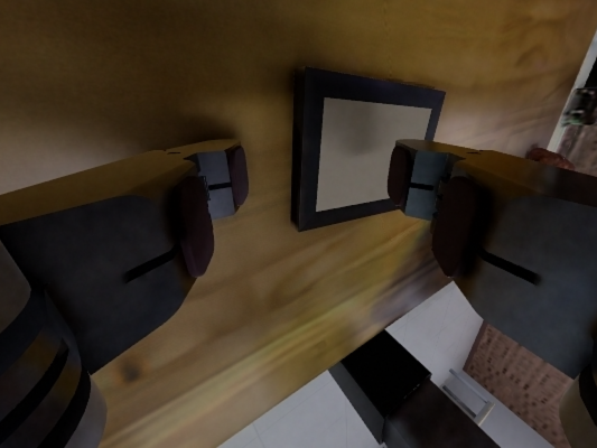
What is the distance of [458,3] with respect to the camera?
203 millimetres

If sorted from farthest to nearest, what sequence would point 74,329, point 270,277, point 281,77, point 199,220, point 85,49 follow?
point 270,277, point 281,77, point 85,49, point 199,220, point 74,329

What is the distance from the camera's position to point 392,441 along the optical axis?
44.4cm

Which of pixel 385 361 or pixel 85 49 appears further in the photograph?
pixel 385 361

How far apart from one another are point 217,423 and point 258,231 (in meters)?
0.235

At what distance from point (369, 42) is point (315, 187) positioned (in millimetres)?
117

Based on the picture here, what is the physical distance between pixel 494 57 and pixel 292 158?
277 mm

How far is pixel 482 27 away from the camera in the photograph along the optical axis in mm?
229

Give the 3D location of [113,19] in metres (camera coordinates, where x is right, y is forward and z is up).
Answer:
(-0.084, 0.113, 0.093)

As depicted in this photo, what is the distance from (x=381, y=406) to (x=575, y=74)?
68.1 cm

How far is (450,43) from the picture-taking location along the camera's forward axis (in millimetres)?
217

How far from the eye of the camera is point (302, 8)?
0.483 ft

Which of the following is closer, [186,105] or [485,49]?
[186,105]

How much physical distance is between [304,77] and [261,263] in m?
0.145

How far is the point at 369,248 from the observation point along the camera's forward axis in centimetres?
28.0

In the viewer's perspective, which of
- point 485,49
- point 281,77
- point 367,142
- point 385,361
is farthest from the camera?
point 385,361

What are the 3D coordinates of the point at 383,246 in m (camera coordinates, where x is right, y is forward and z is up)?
(0.109, 0.294, -0.030)

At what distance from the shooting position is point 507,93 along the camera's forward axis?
299 mm

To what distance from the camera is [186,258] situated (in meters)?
0.069

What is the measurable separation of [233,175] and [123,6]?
0.294 ft

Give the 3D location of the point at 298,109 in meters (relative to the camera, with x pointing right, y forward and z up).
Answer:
(0.001, 0.161, 0.078)

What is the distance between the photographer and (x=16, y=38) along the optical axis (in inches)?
4.05

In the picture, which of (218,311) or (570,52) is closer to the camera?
(218,311)
